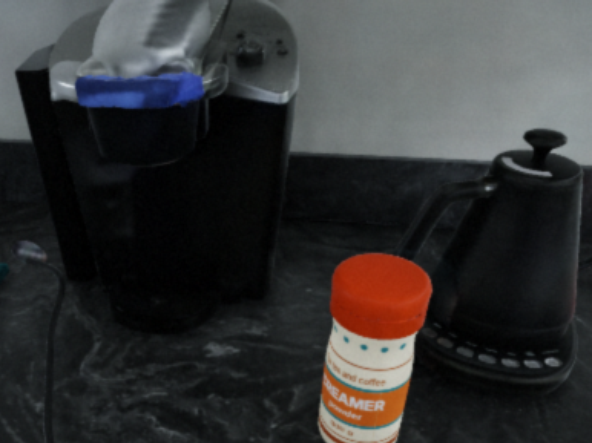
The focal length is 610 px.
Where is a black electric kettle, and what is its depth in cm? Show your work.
Location: (497, 290)
Edges: (481, 343), (508, 182)
Apparent size = √((508 − 481)² + (343 − 182)²) = 163 px
Physical size ≈ 16.0 cm
Distance from the camera = focal length × physical size / apparent size = 610 × 16.0 / 163 = 59.9 cm
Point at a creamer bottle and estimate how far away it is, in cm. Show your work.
Location: (365, 428)
Edges: (322, 383), (406, 399)
Apparent size = √((406 − 322)² + (399 − 383)²) = 86 px
Physical size ≈ 6.9 cm
Distance from the camera = focal length × physical size / apparent size = 610 × 6.9 / 86 = 48.9 cm
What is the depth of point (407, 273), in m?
0.46
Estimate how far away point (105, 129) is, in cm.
53.1
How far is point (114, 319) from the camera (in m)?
0.71
